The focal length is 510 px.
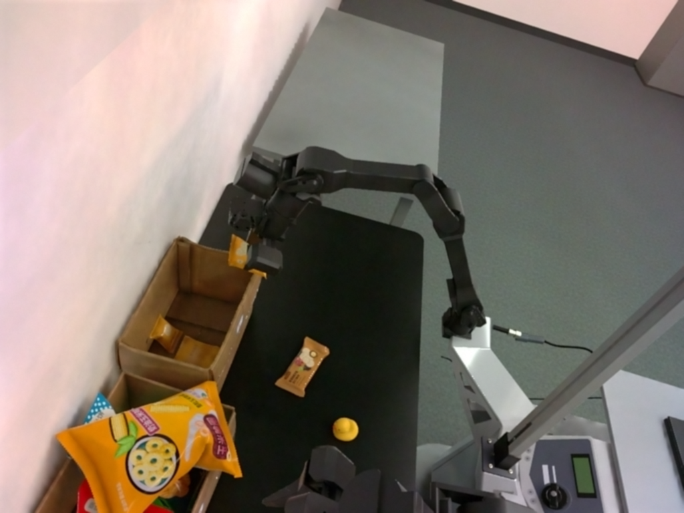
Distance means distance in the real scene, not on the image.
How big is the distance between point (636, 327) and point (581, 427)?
602 mm

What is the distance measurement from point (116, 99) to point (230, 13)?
0.515 metres

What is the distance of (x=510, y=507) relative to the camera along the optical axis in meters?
0.439

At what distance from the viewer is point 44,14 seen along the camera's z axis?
1.471 ft

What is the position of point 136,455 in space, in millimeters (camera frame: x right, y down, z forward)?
(-282, 274, 696)

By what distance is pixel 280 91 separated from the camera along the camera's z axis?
209.9 centimetres

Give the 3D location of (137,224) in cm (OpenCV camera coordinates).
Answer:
(-33.4, -5.3, 83.0)

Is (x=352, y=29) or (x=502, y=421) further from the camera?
(x=352, y=29)

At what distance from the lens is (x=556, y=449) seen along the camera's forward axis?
39.70 inches

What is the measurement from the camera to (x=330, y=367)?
1127mm

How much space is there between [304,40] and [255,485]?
216.1 centimetres

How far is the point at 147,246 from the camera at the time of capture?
91.2 cm

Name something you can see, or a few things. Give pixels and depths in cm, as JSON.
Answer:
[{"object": "small snack packet", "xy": [234, 254], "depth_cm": 97.4}, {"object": "yellow toy duck", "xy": [350, 430], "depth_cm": 101.4}, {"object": "large chips bag", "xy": [178, 444], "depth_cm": 71.9}]

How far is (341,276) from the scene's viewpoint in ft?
4.329

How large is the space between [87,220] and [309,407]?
602 mm

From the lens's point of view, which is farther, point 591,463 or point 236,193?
point 236,193

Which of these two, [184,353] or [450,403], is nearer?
[184,353]

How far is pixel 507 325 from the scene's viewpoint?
2.288 metres
